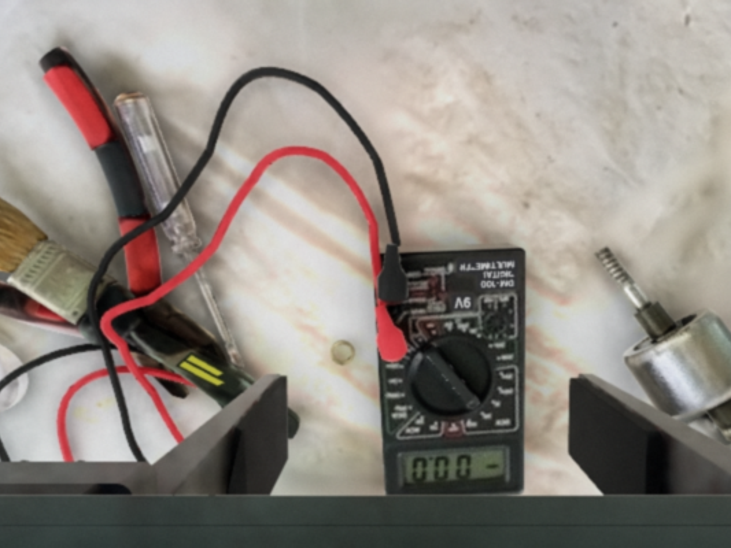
Q1. Depth to the black multimeter seen at (427, 355), please.
A. 20.7 centimetres
B. 10.5 centimetres
A1. A

Q2. Please tell me whether point (587, 447) or the clear cylinder seen at (154, 173) is farther from the camera.
A. point (587, 447)
B. the clear cylinder seen at (154, 173)
A2. B

Q3. Camera-to-point (691, 492) range?
A. 8.0 centimetres
B. 27.1 centimetres
C. 4.4 centimetres
D. 14.7 centimetres
A3. A

Q4. Where along the depth axis is point (424, 407), counting from the camera?
A. 10.6 centimetres
B. 21.5 centimetres
A4. B

Q5. I need the depth offset of point (384, 311) relative to point (92, 513), please.
A. 5.2 centimetres
B. 14.6 centimetres
C. 24.5 centimetres
D. 8.7 centimetres
A5. B

Q6. how far apart the black multimeter seen at (427, 355) and point (414, 296)
A. 2.7 centimetres
B. 5.1 centimetres
C. 9.5 centimetres
D. 17.9 centimetres
A6. A

Q7. Could you estimate how far point (451, 340) is from the camera?
A. 7.7 centimetres
B. 4.7 centimetres
C. 12.7 centimetres
D. 20.9 centimetres
A7. D

Q8. the camera and point (414, 296) less than 31 centimetres apart?
A. No
B. Yes
A8. B

